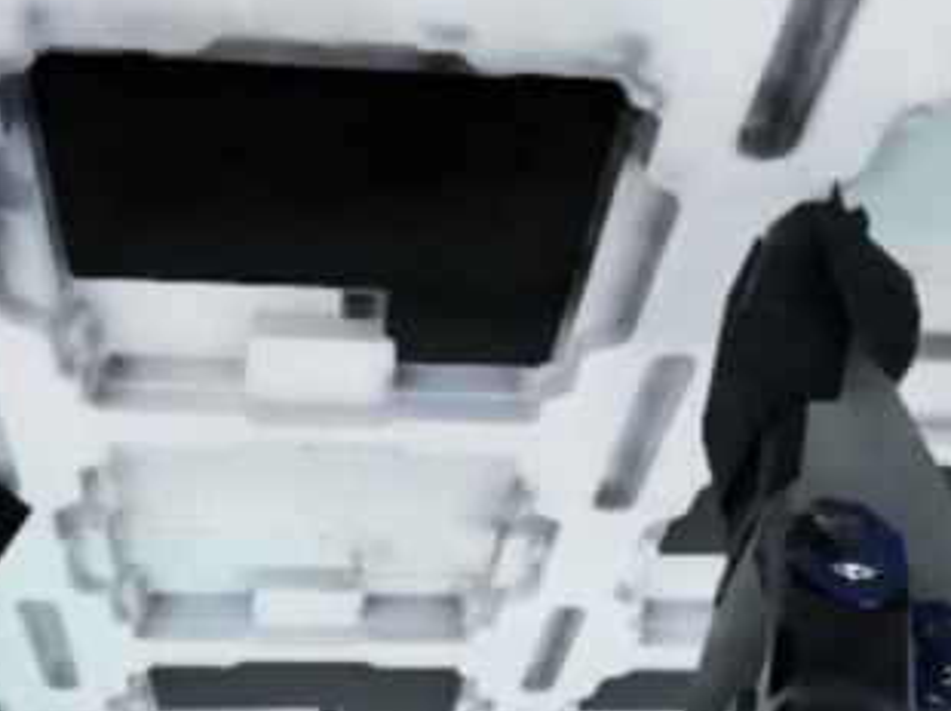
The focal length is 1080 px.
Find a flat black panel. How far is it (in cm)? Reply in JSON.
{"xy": [314, 163], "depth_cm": 15.8}
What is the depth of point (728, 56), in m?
0.138
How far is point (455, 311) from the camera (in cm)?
18.2
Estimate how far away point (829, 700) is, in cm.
6.6
